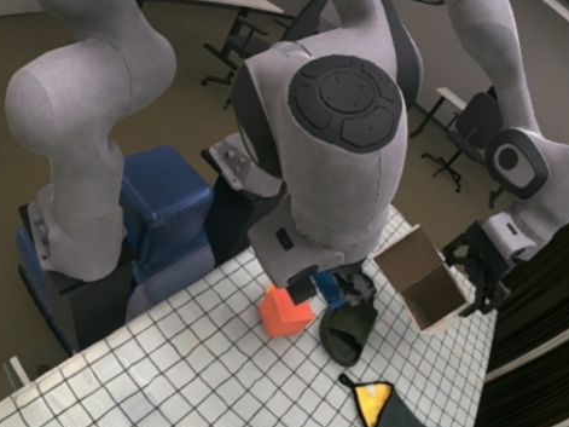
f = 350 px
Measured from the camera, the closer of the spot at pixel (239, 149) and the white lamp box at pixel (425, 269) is the white lamp box at pixel (425, 269).
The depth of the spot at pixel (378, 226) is 11.0 in.
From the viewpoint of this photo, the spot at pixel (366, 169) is 7.7 in away.
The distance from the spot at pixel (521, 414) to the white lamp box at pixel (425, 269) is 29.4 in.
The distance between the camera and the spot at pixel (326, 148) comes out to 7.4 in.
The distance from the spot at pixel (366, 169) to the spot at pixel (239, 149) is 27.5 in.
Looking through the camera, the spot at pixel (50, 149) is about 11.6 in away.
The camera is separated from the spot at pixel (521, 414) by 30.5 in.
